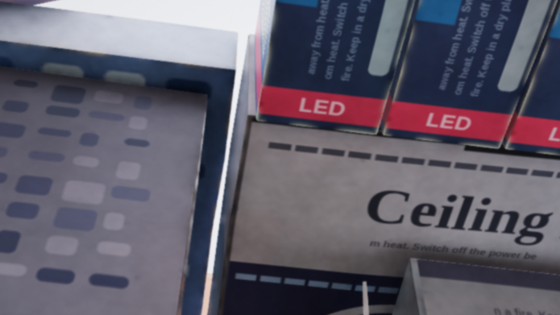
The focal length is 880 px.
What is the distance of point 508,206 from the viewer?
0.29m

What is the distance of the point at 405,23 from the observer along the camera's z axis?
0.798 feet

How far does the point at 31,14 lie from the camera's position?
0.32 m

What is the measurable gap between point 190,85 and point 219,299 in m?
0.08

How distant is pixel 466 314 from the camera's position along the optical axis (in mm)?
274

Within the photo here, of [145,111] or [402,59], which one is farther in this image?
[145,111]

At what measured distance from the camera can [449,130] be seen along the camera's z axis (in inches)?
10.48

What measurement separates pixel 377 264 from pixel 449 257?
0.03 m

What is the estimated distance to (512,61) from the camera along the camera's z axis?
25.1cm

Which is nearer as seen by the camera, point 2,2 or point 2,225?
point 2,225

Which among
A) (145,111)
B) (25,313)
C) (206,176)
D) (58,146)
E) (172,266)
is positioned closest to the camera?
(25,313)

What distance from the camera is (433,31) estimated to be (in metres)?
0.24

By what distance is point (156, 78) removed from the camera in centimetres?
31.8

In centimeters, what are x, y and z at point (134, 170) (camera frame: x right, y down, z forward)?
(-4.6, 0.4, 27.9)

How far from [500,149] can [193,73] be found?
0.364 ft

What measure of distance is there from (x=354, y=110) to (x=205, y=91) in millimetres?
78

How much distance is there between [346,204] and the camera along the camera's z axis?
289mm

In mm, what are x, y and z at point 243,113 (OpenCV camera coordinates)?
(-12, -14, 283)

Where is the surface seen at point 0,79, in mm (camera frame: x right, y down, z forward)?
(-97, -27, 307)

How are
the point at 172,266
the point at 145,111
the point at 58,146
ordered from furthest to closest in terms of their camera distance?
1. the point at 145,111
2. the point at 58,146
3. the point at 172,266

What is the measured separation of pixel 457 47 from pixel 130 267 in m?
0.11

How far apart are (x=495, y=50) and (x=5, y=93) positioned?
6.43 inches

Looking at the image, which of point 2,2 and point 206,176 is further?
point 206,176
